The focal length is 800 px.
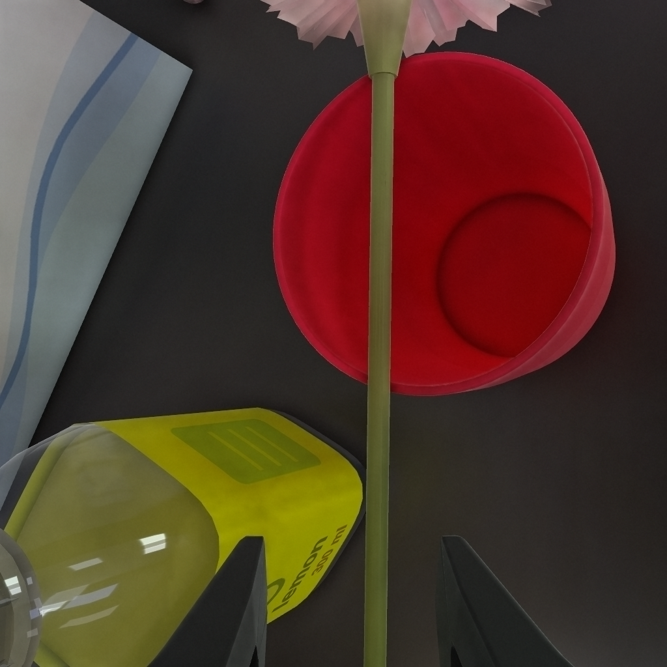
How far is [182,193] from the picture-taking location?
0.304 meters

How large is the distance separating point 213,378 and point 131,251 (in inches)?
2.49

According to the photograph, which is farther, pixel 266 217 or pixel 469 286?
pixel 266 217

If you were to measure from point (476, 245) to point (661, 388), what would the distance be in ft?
0.225

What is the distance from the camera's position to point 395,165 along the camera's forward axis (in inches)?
8.19

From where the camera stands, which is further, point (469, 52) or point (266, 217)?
point (266, 217)

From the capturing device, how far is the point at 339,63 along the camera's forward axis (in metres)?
0.279

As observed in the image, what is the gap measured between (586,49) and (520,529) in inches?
5.82

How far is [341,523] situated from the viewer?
0.239 metres

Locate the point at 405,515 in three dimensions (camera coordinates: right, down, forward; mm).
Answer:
(23, 59, 259)

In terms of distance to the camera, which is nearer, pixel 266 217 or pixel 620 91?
pixel 620 91

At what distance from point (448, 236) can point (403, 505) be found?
0.088 m

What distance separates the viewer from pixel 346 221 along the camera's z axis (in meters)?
0.205

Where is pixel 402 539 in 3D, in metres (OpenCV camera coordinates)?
(0.022, 0.067, 0.259)

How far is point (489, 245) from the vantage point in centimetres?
24.6

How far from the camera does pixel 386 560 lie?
0.529 ft

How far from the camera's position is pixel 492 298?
9.62 inches
